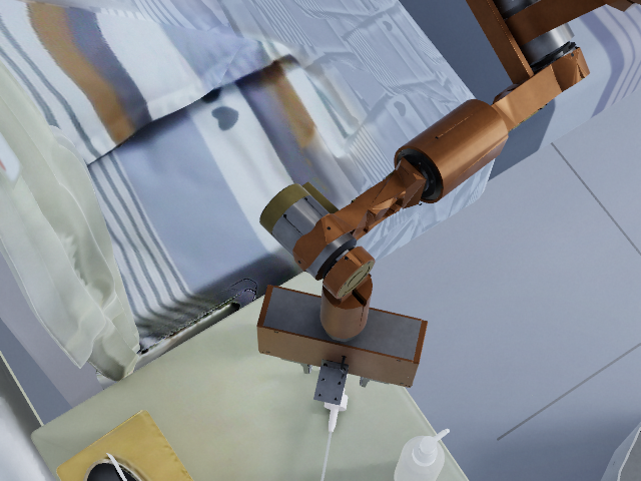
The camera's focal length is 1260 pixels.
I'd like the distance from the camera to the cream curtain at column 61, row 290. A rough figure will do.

109 cm

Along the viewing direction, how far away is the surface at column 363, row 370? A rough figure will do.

122 cm

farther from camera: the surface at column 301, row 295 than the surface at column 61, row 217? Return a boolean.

true

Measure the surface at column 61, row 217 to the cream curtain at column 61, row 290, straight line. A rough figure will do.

9 cm

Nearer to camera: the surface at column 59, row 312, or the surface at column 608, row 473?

the surface at column 59, row 312

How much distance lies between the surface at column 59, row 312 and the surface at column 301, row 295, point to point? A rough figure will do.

23 cm

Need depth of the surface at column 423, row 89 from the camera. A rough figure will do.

173 cm

